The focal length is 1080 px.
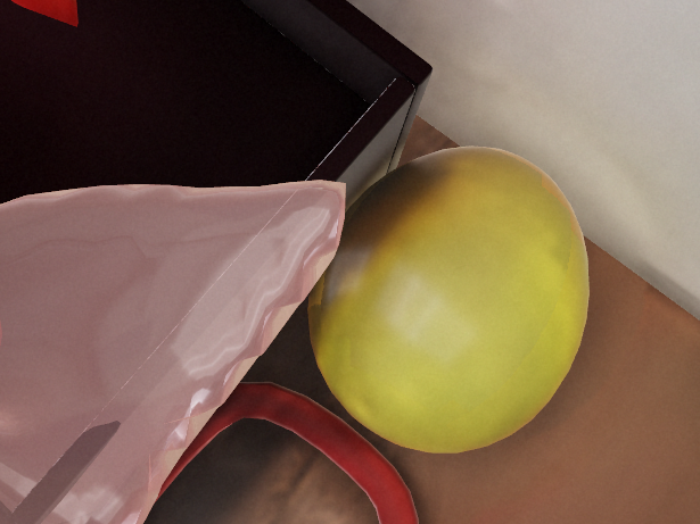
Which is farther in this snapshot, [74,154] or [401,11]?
[401,11]

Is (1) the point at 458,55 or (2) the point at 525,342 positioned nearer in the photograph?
(2) the point at 525,342

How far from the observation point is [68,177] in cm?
22.8

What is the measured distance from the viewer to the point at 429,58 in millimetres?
260

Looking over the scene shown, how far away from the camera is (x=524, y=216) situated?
21.6 centimetres

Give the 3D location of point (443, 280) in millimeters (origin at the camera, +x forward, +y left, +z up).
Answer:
(209, -18, -4)

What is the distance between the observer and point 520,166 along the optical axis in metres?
0.23

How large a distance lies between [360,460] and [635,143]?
0.310 feet

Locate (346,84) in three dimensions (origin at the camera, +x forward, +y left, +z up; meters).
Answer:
(0.225, 0.001, 0.037)

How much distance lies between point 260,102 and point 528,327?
7.3 centimetres

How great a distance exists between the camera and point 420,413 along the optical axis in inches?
8.46

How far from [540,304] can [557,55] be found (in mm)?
49

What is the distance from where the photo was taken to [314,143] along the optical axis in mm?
221

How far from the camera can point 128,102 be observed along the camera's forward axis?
231 millimetres

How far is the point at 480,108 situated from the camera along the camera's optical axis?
0.860ft

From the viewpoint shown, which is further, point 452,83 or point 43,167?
point 452,83

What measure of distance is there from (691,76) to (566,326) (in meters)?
0.06
